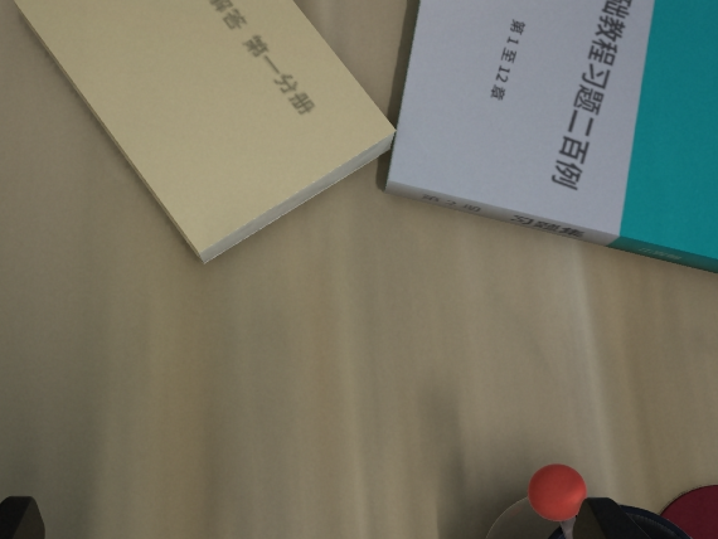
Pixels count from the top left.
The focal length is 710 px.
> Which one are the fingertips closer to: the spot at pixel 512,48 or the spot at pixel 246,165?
My pick is the spot at pixel 246,165.
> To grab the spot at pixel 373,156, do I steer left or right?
Easy: right.
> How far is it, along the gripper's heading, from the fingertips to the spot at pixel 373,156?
About 30.5 centimetres.
